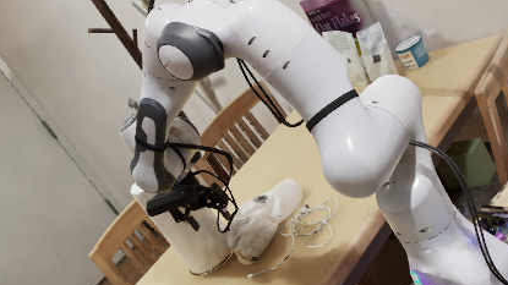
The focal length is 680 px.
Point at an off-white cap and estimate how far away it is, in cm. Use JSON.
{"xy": [255, 222], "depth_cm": 174.2}
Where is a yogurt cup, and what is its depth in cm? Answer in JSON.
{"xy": [419, 56], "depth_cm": 210.0}
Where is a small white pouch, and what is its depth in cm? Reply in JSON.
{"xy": [371, 47], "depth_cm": 215.7}
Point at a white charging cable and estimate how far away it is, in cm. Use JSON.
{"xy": [305, 210], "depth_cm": 176.4}
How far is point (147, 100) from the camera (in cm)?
126.4
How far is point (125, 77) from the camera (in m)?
3.32
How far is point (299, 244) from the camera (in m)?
1.67
